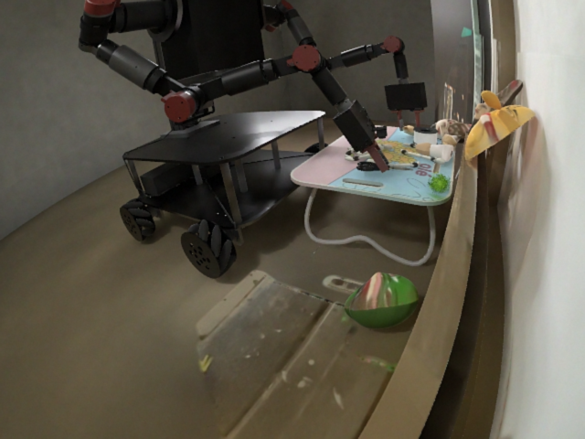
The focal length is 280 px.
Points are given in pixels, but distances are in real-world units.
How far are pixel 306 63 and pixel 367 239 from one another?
456mm

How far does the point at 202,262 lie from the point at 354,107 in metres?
0.528

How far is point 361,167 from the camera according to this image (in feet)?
2.097

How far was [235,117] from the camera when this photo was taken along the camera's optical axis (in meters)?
1.085

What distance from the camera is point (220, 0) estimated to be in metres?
0.613

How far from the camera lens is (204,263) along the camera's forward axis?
686mm

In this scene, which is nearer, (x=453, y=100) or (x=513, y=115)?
(x=513, y=115)

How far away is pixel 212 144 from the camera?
0.743 meters

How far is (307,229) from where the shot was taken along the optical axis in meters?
0.822

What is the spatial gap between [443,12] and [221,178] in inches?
48.68

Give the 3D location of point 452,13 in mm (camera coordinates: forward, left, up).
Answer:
(809, -665, 859)

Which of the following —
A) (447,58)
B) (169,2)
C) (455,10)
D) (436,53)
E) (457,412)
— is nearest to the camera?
(457,412)

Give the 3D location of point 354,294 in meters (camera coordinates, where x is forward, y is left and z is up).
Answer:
(0.559, -0.128, -0.157)

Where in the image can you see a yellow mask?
(488, 133)

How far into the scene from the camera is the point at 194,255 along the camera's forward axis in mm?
695

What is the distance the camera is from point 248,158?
113.2 cm

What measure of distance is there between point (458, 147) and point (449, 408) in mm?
1117

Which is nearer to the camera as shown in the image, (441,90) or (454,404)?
(454,404)
